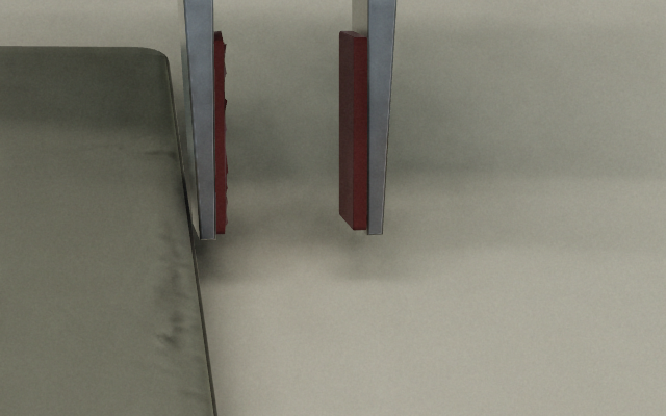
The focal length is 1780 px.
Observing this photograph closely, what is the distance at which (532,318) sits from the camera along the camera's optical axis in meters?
0.40

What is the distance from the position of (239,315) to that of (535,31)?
175mm

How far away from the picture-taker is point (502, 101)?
0.48 m

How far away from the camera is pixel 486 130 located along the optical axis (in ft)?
1.54

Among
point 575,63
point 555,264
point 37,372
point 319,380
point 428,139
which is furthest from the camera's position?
point 575,63

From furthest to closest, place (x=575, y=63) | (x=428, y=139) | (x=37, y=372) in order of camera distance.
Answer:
(x=575, y=63)
(x=428, y=139)
(x=37, y=372)

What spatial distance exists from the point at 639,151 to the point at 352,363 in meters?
0.13

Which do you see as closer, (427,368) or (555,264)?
(427,368)

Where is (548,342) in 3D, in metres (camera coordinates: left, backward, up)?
(-0.047, -0.388, -0.029)

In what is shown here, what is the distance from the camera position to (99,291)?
14.01 inches

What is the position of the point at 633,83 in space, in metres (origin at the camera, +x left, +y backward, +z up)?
(-0.084, -0.500, 0.035)

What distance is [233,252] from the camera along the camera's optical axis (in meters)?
0.41

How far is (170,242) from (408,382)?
58 mm

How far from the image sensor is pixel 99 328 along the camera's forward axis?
0.34 m

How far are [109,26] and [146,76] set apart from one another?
2.66 inches

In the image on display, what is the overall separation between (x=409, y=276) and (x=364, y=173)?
0.099 feet

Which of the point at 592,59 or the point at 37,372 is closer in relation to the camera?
the point at 37,372

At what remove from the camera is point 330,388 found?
36.8 centimetres

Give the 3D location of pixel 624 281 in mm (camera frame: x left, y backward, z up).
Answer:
(-67, -411, -17)

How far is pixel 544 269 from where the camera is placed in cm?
41.3

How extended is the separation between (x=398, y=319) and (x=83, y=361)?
0.274 feet

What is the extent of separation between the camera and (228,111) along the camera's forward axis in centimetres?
46.8

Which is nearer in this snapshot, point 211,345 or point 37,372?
point 37,372
